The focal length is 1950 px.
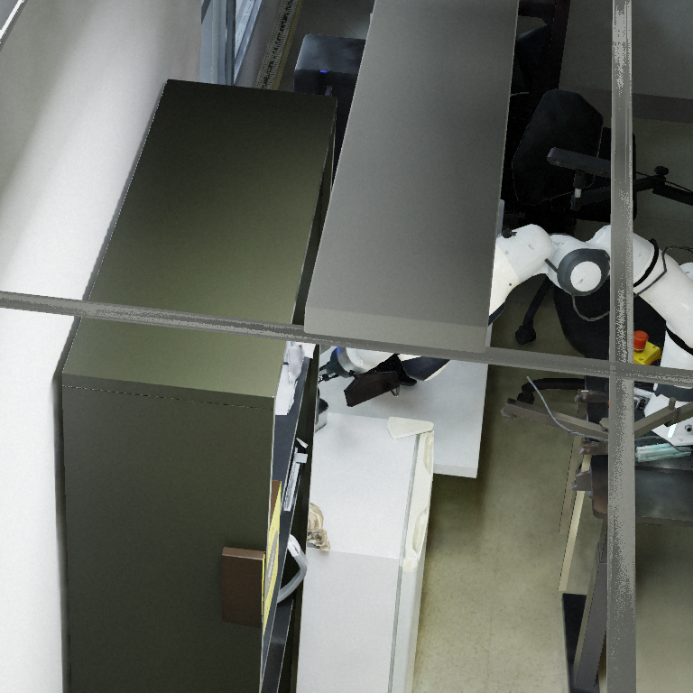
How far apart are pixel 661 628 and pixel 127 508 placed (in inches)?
104.39

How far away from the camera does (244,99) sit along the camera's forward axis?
356.4 cm

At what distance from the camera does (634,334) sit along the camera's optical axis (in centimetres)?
474.2

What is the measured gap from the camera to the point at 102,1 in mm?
2972

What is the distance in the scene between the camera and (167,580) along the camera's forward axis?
312.4 centimetres

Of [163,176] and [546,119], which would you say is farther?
[546,119]

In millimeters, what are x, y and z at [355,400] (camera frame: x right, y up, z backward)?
(19, -117, -4247)

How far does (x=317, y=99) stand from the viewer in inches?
140.97

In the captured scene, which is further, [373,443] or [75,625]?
[373,443]

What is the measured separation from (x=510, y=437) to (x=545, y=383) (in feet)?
0.65

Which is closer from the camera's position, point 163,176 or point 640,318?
point 163,176

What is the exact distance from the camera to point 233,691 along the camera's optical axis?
3.26 m

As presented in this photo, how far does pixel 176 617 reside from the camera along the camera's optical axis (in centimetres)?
317.2

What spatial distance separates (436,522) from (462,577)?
0.755ft

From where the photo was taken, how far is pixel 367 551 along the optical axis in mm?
4296

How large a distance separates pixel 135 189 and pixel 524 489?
8.903ft

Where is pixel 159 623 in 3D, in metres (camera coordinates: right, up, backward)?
(-0.305, -0.451, -3.183)
